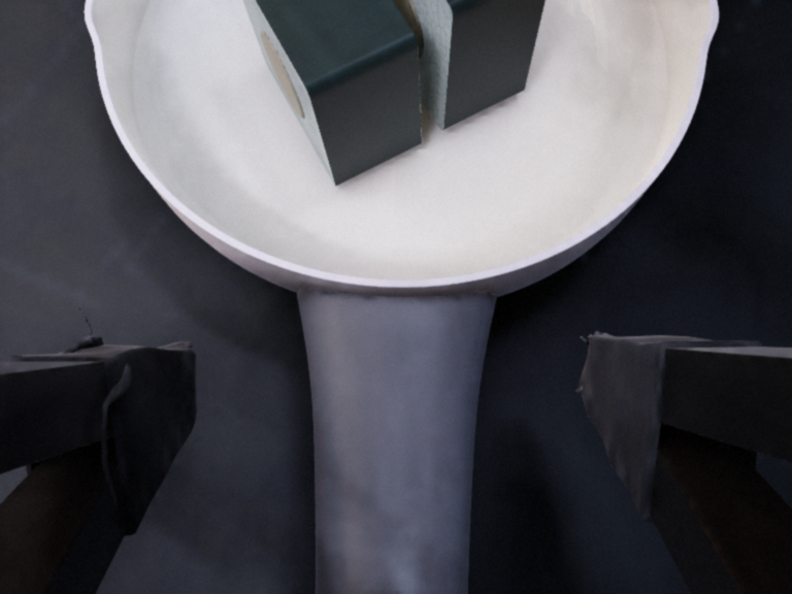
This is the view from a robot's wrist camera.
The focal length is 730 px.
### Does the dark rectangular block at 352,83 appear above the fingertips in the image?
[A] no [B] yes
B

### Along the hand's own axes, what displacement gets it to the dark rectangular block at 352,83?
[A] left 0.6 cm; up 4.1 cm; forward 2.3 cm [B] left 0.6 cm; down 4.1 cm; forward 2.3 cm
A

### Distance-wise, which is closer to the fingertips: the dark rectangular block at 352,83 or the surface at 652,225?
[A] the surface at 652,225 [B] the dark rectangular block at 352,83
B

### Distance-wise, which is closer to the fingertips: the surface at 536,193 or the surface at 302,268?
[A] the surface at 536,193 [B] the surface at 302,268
B

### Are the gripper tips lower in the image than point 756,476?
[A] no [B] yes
A

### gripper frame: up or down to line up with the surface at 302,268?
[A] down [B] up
B

